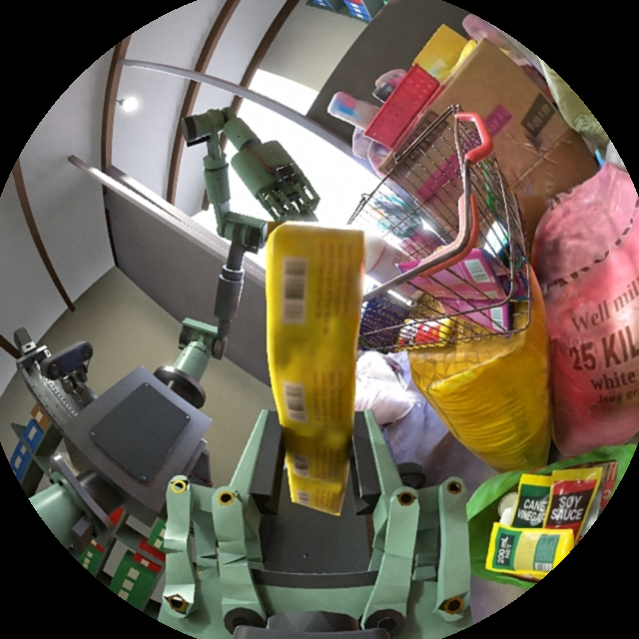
**how far to the wire basket at pixel (459, 248) from the fingertips**
0.127 meters

